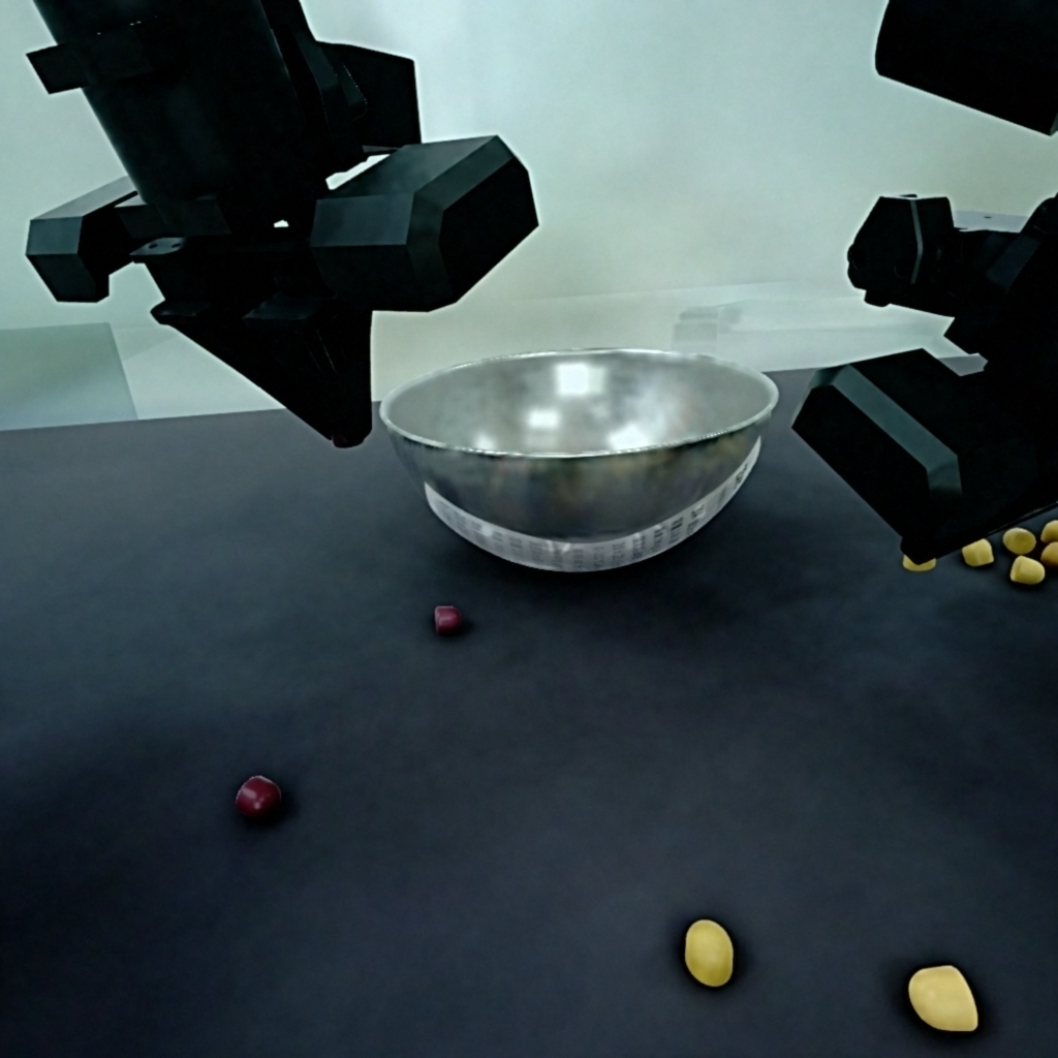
[request] Give me the range from the camera to the red candy at x=261, y=797. (in inches)
[reply] 9.5 in
[request] Would you mind estimating how wide the red candy at x=261, y=797 is? (in inches)
[reply] 0.6 in
[request] Which one's further back, the yellow candy at x=942, y=992 or the steel bowl?
[reply] The steel bowl
